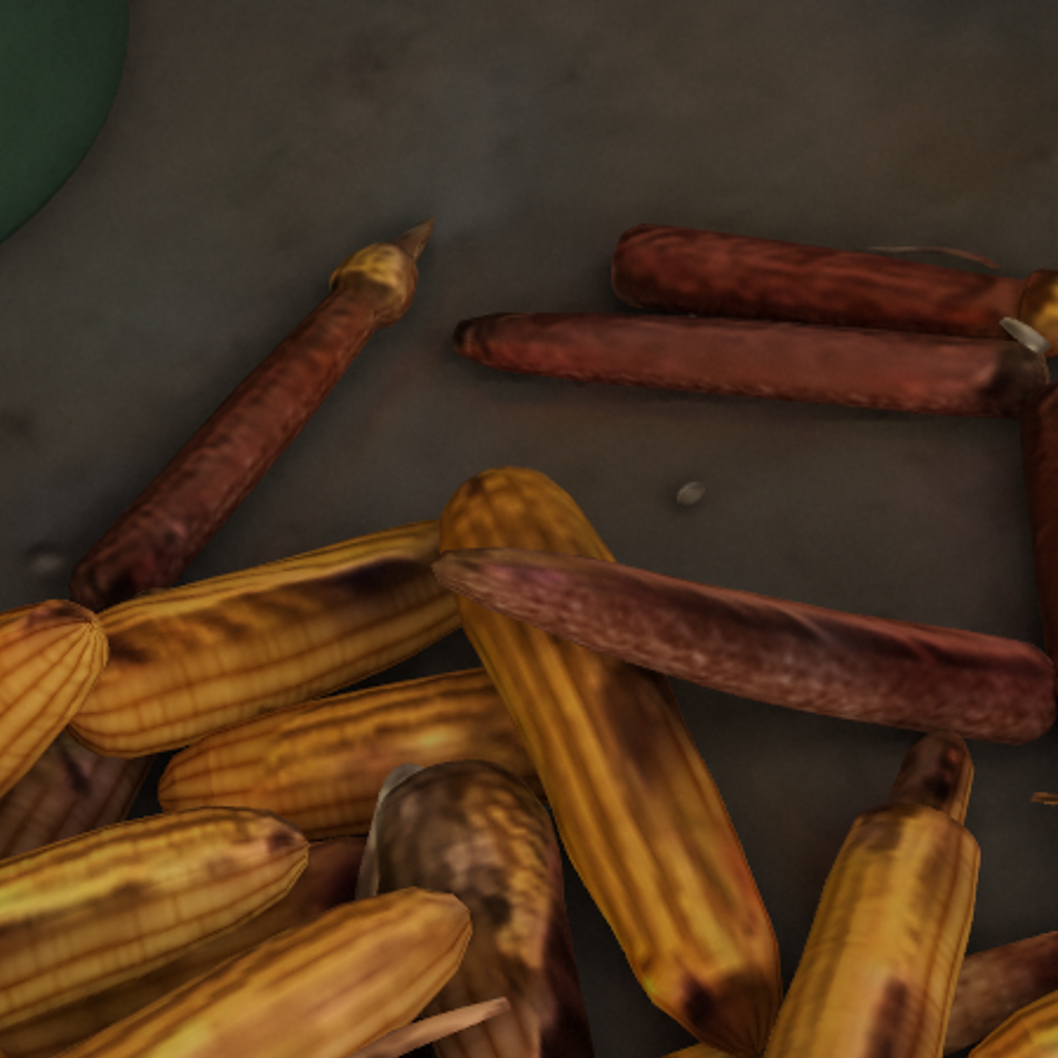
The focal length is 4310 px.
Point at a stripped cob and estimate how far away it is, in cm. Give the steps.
Position in the image: (231, 447)
Endpoints: (232, 390), (291, 442)
Size in the image = sqrt((291 - 232)^2 + (442 - 390)^2) = 79 px
Actual size: about 2.5 cm
Depth = focal length * actual size / size in the image = 4310 * 2.5 / 79 = 136.4 cm
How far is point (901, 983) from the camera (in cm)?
113.9
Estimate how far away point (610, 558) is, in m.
1.238
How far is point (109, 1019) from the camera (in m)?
1.230
